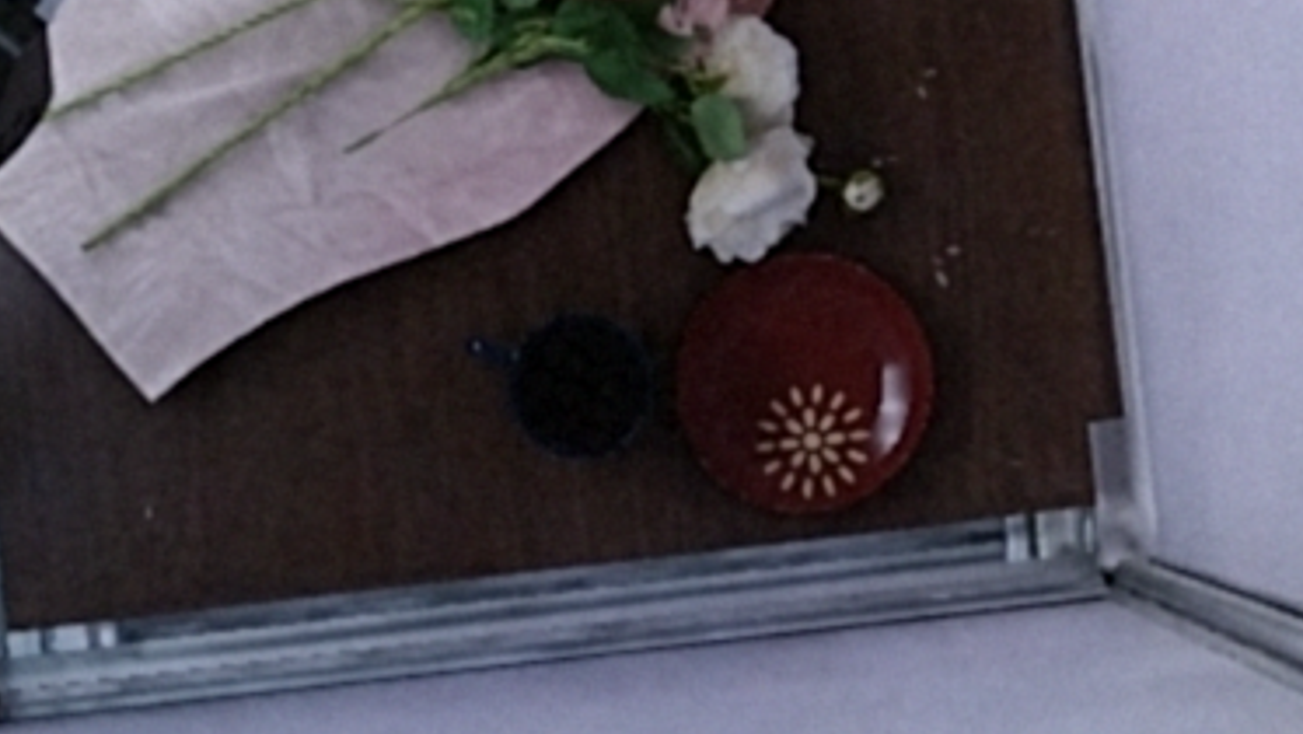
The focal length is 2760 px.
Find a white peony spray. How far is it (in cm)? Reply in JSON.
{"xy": [759, 190], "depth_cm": 162.6}
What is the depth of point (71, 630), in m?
1.741
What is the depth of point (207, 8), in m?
1.704
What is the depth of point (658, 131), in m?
1.704
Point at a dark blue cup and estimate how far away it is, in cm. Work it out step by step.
Pixel: (592, 361)
Edges: (549, 318), (583, 460)
Size in the image = √((583 − 549)² + (460 − 318)²) = 146 px
True size ≈ 8.9 cm
Depth = focal length × true size ÷ size in the image = 2760 × 8.9 ÷ 146 = 168.2 cm
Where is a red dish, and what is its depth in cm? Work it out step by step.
Pixel: (801, 421)
Edges: (675, 382), (932, 382)
Size in the image = 932 − 675 = 257 px
True size ≈ 15.7 cm
Depth = focal length × true size ÷ size in the image = 2760 × 15.7 ÷ 257 = 168.6 cm
